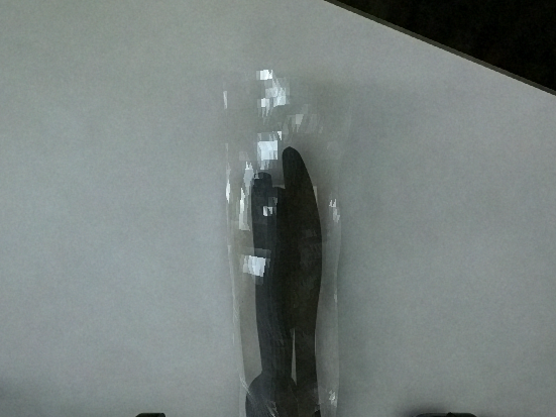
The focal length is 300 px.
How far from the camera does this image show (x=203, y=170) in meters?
0.150

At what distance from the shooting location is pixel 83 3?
14.1cm

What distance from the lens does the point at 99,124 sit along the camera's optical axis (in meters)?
0.148

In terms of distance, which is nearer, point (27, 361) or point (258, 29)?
point (258, 29)

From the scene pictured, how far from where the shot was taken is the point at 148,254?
0.511 ft

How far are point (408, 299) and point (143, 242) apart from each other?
14.1 centimetres

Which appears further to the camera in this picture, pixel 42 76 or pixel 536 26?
pixel 536 26

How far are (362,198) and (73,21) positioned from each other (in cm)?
15.7

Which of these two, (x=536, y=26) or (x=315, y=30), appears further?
(x=536, y=26)

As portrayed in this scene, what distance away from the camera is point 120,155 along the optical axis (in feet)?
0.490

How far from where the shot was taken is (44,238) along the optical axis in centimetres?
15.5

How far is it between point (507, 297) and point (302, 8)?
0.178 meters

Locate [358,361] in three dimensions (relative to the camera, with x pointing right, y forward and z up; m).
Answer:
(0.045, 0.162, -0.085)

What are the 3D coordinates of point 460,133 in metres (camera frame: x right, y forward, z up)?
(0.089, 0.146, 0.036)

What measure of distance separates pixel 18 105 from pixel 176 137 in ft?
0.246

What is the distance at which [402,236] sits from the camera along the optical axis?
153mm

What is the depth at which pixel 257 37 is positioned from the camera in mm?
142
